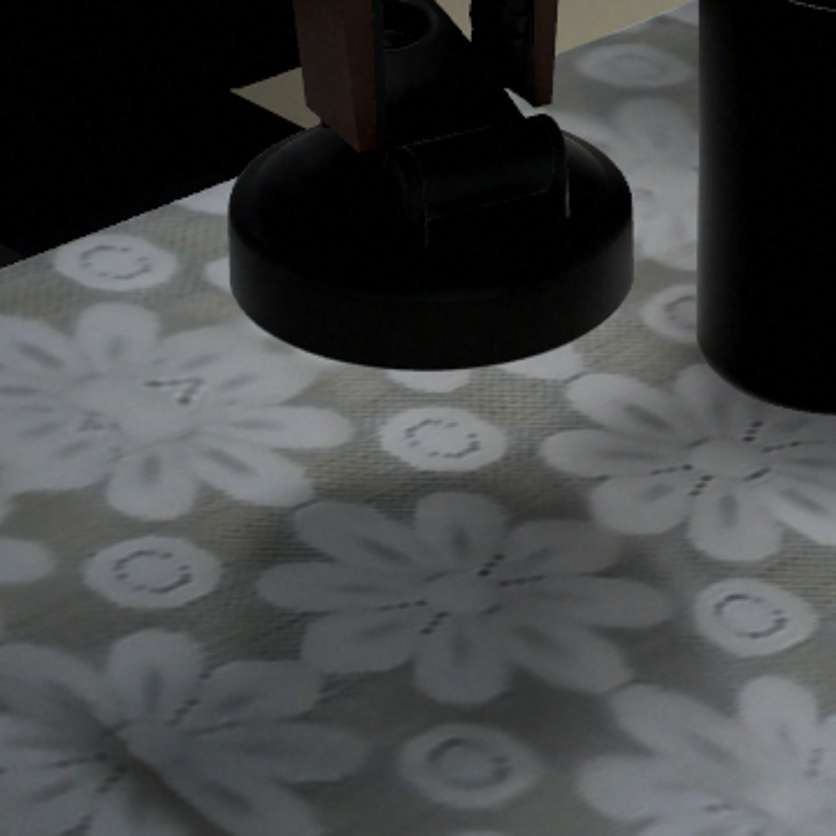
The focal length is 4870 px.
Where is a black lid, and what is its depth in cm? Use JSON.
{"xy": [505, 249], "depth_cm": 105.6}
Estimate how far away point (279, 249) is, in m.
1.06
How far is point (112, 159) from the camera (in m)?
2.52
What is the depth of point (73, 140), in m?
2.44
